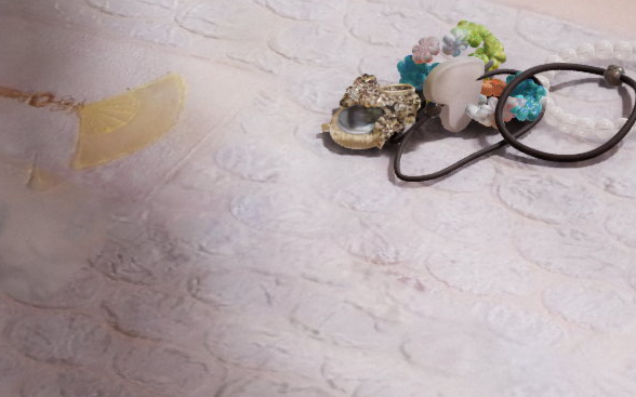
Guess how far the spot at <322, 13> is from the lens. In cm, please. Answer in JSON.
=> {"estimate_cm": 125.1}
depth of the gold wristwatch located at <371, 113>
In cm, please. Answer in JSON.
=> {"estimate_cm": 117.4}
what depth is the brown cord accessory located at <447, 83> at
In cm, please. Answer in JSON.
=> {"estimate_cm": 115.8}
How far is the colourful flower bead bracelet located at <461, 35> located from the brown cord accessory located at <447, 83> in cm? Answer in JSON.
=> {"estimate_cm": 3.1}
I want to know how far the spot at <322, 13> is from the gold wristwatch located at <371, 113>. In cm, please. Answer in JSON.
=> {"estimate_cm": 9.2}
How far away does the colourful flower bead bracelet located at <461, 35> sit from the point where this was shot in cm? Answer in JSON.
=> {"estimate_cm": 118.0}
